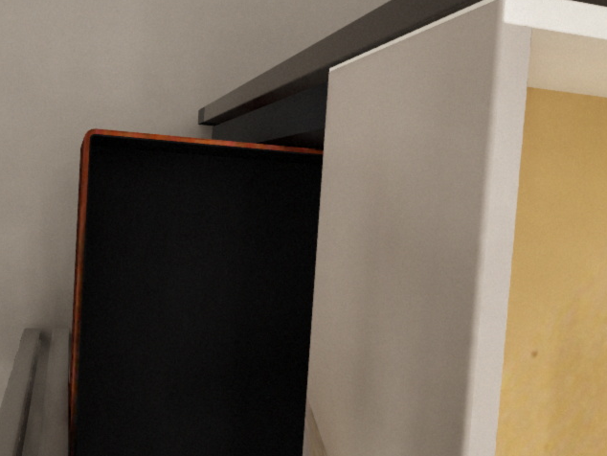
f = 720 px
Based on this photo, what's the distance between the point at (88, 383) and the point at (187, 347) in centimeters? It comes to 7.5 centimetres.
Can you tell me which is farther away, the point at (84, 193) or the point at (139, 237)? Probably the point at (139, 237).
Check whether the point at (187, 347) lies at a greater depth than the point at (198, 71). no
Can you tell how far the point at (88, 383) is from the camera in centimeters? Looks like 52.1 centimetres.
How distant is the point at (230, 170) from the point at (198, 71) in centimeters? Estimated: 20.0 centimetres.
